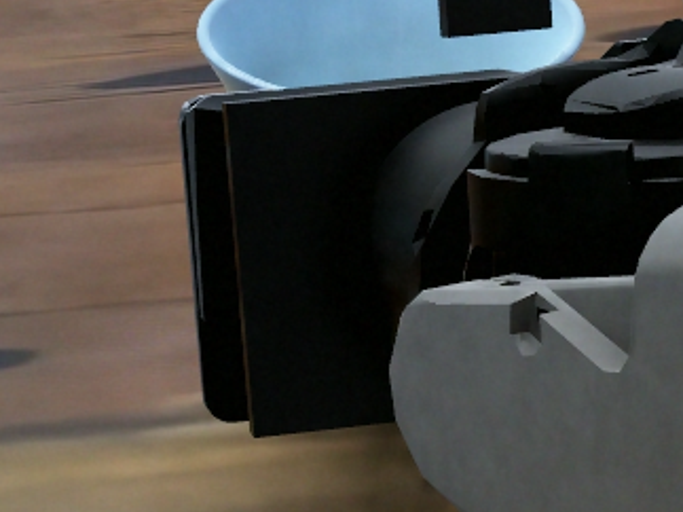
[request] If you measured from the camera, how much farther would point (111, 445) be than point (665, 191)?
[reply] 22.2 cm
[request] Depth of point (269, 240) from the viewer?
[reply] 42.3 cm
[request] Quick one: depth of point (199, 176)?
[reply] 43.8 cm
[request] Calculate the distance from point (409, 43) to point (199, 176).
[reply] 11.9 cm
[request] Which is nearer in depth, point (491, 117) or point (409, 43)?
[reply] point (491, 117)
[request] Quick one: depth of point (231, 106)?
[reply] 41.8 cm
